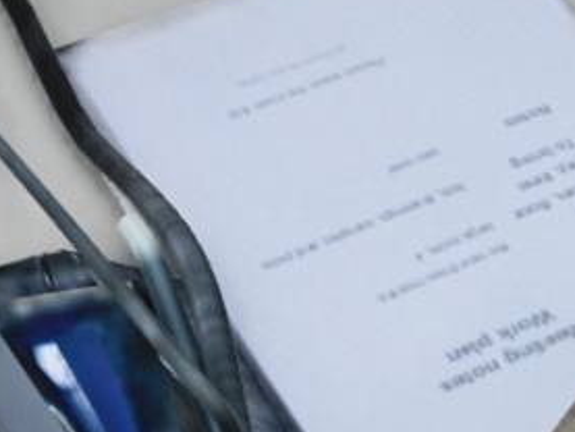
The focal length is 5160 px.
What depth would a depth sensor at the camera report for the black cable at x=214, y=341? -> Roughly 2.01m.
How far away does pixel x=389, y=50 sit from the point where this was shot? -> Roughly 2.16m.
What's the 3D distance the black cable at x=214, y=341 to pixel x=393, y=204? -> Roughly 0.13m.
What's the range from the camera to pixel x=275, y=75? -> Roughly 2.15m.
Measure the straight-line distance from pixel x=401, y=109 to pixel x=297, y=59. -> Roughly 0.05m.
What's the distance to pixel x=117, y=150 from the camera position? -> Roughly 2.12m.
Tell me the distance from the viewpoint to pixel x=401, y=109. -> Roughly 2.14m.
I want to know how far pixel x=187, y=198 is from the camera. -> Roughly 2.10m.
